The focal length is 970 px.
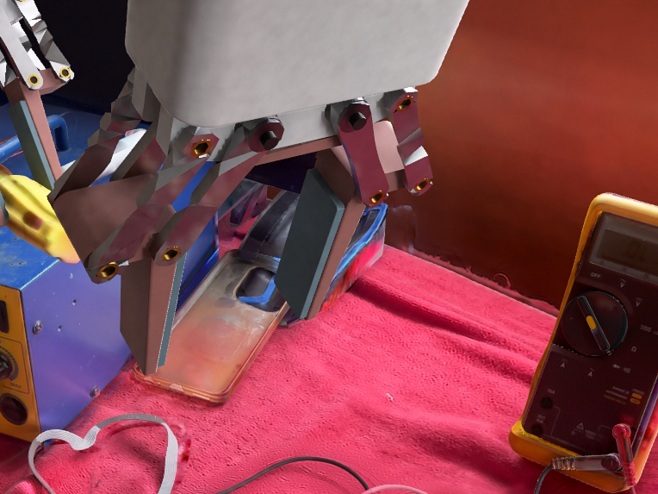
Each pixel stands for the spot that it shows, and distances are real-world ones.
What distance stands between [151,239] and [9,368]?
37.5 centimetres

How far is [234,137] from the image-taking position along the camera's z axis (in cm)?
25.3

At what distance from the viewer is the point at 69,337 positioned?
629 mm

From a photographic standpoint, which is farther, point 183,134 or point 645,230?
point 645,230

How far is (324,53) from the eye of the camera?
9.22 inches

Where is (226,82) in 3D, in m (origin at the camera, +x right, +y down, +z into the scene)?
(-0.024, -0.038, 0.224)

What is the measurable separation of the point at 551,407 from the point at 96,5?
1.819ft

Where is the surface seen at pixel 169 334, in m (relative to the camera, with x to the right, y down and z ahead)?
(-0.051, 0.028, 0.313)

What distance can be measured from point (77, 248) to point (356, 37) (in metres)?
0.095

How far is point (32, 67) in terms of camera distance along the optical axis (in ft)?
1.709

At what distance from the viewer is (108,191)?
0.274 m

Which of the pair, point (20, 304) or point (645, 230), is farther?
point (645, 230)

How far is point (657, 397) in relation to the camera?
24.03 inches

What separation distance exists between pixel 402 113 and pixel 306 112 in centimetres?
3.2

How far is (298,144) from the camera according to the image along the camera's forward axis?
10.77 inches

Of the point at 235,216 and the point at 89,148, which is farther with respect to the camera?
the point at 235,216

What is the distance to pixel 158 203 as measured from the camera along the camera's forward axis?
253 millimetres

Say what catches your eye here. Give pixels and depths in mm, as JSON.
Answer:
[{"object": "yellow multimeter", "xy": [608, 394], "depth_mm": 614}, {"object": "translucent phone case", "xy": [204, 343], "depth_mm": 745}, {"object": "grey ribbon cable", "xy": [77, 446], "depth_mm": 624}]
